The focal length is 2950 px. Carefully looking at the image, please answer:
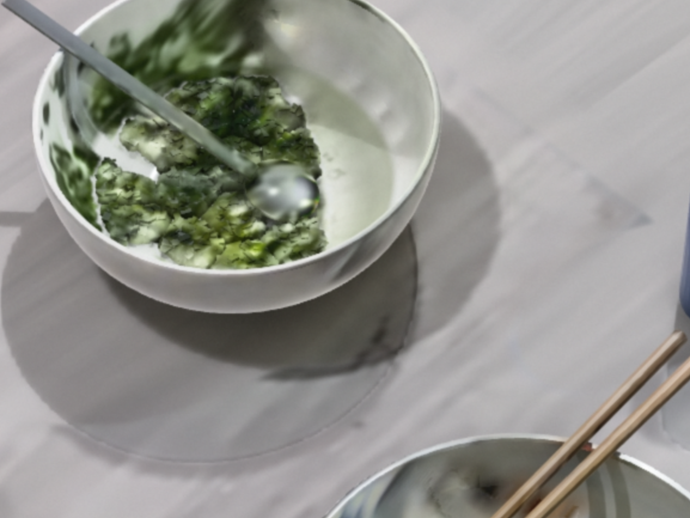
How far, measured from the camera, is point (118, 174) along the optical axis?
1.355 m

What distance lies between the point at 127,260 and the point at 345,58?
0.173 metres

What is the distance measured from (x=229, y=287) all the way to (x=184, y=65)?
165mm

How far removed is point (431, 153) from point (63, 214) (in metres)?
0.163

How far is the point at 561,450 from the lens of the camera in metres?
1.190

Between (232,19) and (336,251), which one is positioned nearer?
(336,251)

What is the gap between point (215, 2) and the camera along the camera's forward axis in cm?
138.0

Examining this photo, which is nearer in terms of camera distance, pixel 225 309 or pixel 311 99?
pixel 225 309

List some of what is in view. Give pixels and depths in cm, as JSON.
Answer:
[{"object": "grey spoon", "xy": [279, 181], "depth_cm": 135.4}, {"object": "chopsticks", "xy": [606, 407], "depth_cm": 120.3}]

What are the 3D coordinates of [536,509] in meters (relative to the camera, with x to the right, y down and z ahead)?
(0.076, 0.099, 1.173)

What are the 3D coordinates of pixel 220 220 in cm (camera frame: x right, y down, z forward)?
(-5.7, -1.7, 134.6)

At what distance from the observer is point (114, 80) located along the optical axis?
1.342 metres

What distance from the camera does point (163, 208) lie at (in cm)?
135.3

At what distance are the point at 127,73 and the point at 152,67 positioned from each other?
0.039 meters

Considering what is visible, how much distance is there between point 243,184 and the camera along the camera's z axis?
4.464 feet

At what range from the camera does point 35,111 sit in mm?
1317

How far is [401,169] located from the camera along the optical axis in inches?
53.02
